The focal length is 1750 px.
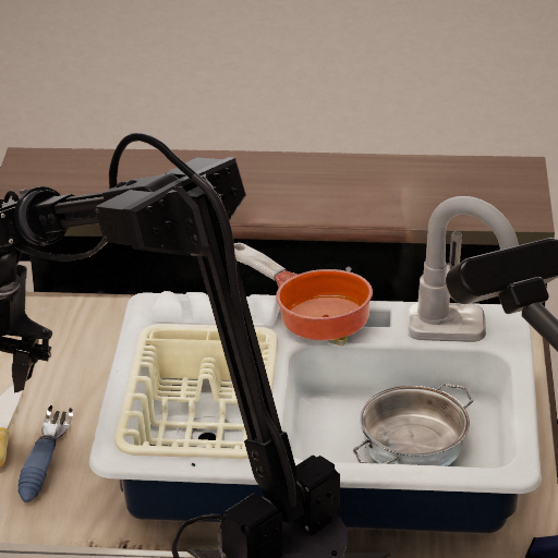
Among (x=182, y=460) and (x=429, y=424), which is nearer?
(x=182, y=460)

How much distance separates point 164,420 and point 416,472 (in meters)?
0.264

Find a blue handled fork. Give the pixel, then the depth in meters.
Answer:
(38, 457), 1.624 meters

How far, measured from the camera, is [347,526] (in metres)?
1.557

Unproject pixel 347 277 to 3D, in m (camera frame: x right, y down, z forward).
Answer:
(0.066, -0.002, 1.700)

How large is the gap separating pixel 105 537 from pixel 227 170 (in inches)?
16.56

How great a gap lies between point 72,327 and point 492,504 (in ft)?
1.708

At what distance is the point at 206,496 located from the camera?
5.064ft

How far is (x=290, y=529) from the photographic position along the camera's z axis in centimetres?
139.2

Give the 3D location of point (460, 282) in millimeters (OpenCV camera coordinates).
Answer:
(125, 3, 1205)

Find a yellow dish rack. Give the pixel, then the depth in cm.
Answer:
(206, 359), 164.7 cm

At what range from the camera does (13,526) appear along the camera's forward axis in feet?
5.166

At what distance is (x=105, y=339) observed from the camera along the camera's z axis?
1.806 metres

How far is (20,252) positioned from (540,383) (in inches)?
21.28

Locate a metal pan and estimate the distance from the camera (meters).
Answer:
[437, 427], 1.639 meters

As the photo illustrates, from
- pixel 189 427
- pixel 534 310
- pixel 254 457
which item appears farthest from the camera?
pixel 189 427

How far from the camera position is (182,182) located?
1.285 metres

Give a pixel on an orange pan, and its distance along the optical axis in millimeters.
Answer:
(311,293), 1713 millimeters

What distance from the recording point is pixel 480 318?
1.674m

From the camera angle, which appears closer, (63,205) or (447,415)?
(63,205)

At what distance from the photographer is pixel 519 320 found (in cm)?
168.3
